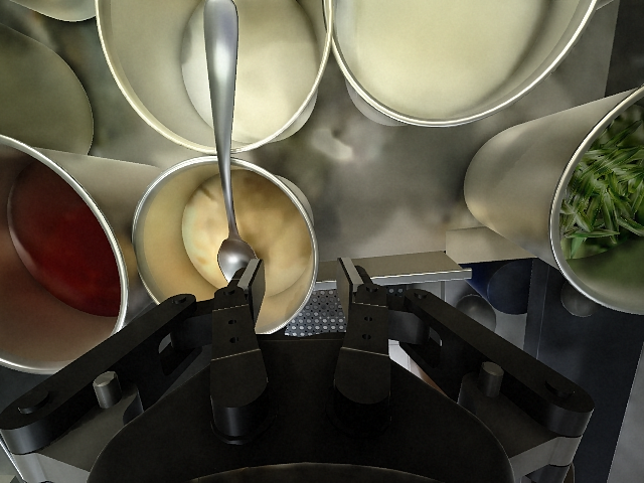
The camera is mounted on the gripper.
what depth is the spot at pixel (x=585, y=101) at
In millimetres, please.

About 238 millimetres from the camera.

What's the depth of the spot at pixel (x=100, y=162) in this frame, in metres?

It's roughly 0.183 metres from the lens.

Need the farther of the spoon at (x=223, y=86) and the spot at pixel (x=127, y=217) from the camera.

My answer is the spot at pixel (x=127, y=217).

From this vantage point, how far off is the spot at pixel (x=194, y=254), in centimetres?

21.6 centimetres from the camera.

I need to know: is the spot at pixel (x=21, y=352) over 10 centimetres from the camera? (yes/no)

yes

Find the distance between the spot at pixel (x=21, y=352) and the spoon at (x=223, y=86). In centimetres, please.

24.1 centimetres

